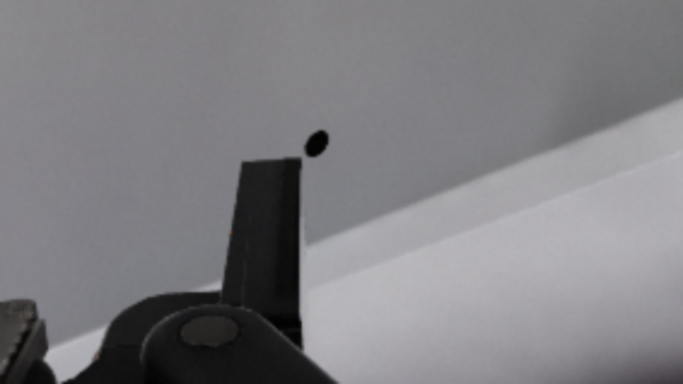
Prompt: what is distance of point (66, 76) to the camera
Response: 306 millimetres

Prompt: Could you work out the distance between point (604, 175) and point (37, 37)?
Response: 158 millimetres

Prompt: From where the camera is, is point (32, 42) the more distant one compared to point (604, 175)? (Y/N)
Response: Y

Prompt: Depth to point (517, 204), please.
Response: 224 millimetres

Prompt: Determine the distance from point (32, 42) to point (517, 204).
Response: 147 millimetres

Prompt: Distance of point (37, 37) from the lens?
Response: 322 millimetres

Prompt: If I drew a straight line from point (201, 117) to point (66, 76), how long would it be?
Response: 52 millimetres

